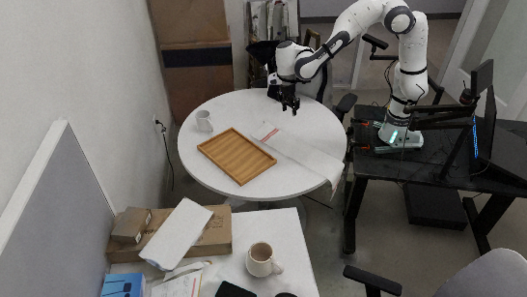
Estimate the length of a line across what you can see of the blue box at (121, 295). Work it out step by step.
Physical size ≈ 13.7 cm
Opposite edges: (100, 295), (143, 295)
Apparent size = 143 - 100 = 43 px
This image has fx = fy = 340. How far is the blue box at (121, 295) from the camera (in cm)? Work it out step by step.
Depth = focal length × physical size / apparent size = 340 × 13.7 / 43 = 108.3 cm
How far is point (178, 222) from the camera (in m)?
1.294
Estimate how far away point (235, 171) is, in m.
1.624
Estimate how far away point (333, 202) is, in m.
2.460
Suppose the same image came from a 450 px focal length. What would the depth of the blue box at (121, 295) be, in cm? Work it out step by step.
Depth = focal length × physical size / apparent size = 450 × 13.7 / 43 = 143.4 cm
